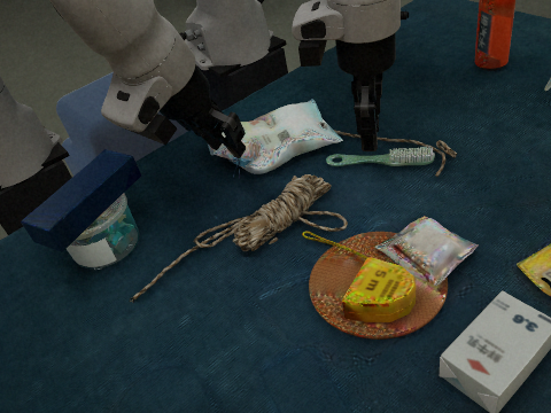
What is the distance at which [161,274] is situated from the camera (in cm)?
70.3

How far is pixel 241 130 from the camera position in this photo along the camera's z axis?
2.427ft

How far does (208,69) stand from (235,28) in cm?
10.5

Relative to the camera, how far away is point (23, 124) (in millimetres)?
930

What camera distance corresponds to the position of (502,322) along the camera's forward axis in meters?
0.532

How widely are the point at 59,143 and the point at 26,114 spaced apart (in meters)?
0.079

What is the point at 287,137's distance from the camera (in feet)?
2.733

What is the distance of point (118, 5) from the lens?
1.819 feet

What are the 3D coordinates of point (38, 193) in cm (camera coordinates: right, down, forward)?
(-41.4, -2.3, 96.6)

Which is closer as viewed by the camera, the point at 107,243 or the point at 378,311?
the point at 378,311

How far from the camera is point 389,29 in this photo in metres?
0.638

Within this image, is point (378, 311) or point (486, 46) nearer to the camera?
point (378, 311)

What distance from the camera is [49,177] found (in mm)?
966

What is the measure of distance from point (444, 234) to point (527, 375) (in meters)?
0.185

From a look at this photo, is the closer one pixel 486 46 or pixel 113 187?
pixel 113 187

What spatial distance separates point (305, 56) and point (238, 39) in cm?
46.2

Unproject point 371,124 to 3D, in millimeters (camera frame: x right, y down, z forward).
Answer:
(124, -106, 701)

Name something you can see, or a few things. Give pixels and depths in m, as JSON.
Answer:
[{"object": "green brush", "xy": [409, 156], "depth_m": 0.781}, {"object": "blue long box", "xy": [60, 210], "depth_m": 0.680}]
